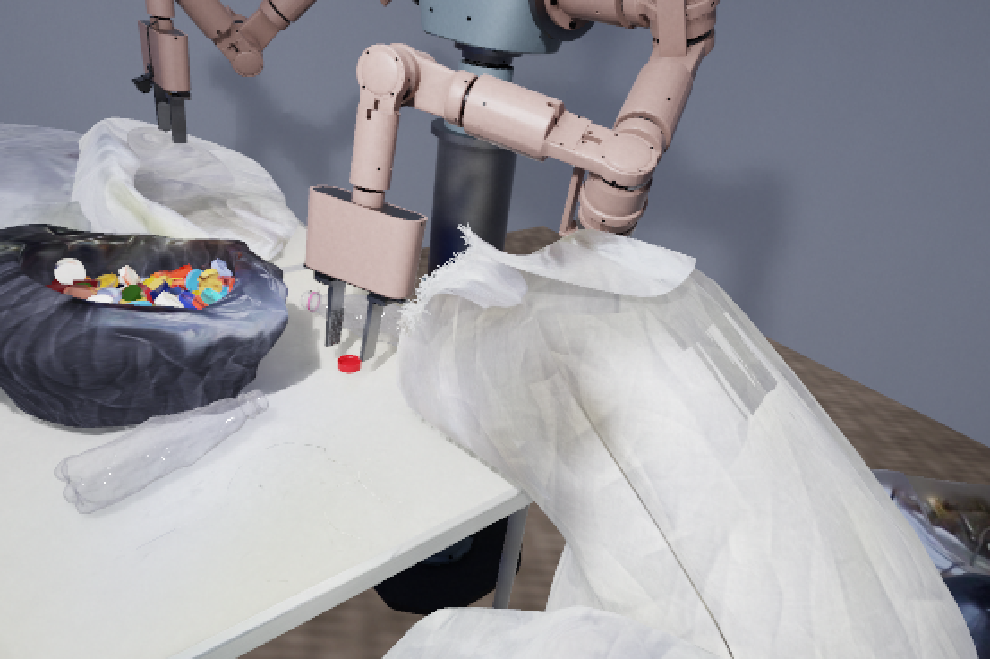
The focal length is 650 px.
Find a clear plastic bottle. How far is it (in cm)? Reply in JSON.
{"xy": [126, 477], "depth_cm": 59.5}
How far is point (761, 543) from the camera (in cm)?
52.3
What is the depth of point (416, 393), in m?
0.736
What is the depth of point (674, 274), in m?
0.606
